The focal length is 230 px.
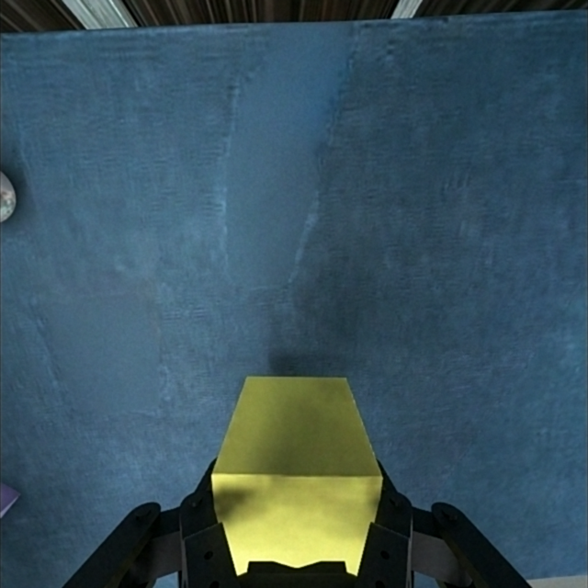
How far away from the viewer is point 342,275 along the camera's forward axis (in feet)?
0.668

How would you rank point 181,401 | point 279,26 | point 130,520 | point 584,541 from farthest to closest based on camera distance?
point 584,541, point 181,401, point 279,26, point 130,520

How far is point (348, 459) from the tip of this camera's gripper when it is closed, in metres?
0.053

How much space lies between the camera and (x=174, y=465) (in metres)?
0.234

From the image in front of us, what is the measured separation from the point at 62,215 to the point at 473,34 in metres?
0.353

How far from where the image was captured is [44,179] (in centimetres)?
18.1

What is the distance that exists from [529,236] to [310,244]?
0.646 ft

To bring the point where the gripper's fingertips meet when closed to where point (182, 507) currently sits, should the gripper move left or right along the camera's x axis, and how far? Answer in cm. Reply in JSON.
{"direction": "left", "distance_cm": 4.6}

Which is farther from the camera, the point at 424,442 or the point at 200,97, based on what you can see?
the point at 424,442

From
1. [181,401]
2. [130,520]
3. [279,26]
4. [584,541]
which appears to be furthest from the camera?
[584,541]

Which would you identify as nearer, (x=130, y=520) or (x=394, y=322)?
(x=130, y=520)

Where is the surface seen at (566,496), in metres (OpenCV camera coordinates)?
(0.313, 0.233, 0.260)

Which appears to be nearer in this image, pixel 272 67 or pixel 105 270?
pixel 272 67

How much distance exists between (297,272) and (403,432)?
0.659 ft

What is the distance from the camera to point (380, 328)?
214mm

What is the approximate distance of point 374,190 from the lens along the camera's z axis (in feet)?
0.627

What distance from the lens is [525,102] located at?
0.183 metres

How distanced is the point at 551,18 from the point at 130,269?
38.7 centimetres

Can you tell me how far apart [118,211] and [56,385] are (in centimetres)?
17.5

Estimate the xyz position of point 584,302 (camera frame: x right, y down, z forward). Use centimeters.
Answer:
(27.8, 0.8, 21.7)

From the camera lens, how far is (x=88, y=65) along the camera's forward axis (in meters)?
0.168

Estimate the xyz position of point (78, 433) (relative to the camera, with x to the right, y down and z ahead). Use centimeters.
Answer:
(-21.2, 13.7, 22.4)

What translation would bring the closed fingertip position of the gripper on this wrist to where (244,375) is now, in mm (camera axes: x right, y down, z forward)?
(-48, -24, 81)

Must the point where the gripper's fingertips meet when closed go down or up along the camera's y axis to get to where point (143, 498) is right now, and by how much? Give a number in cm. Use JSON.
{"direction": "down", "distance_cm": 11.5}

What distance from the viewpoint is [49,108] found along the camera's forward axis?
172 mm

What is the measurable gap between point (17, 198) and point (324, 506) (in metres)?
0.301

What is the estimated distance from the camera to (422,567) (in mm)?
85
